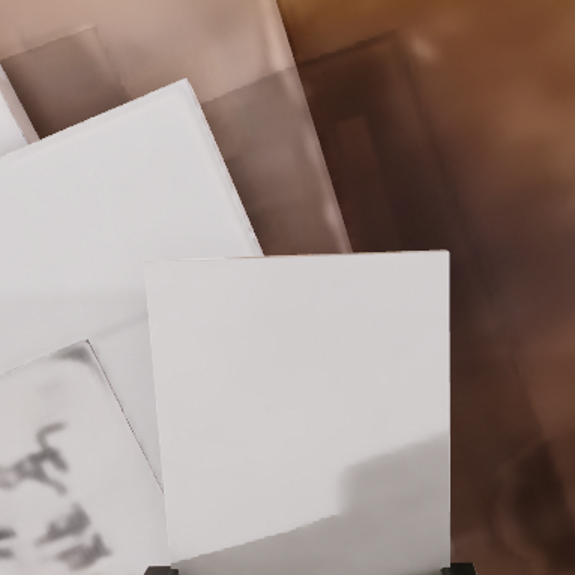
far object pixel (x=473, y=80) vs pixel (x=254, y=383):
pixel (x=473, y=80)
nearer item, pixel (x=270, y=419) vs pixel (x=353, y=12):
pixel (x=270, y=419)
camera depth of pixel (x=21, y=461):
218mm
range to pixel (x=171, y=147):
212mm
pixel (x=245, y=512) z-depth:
147mm
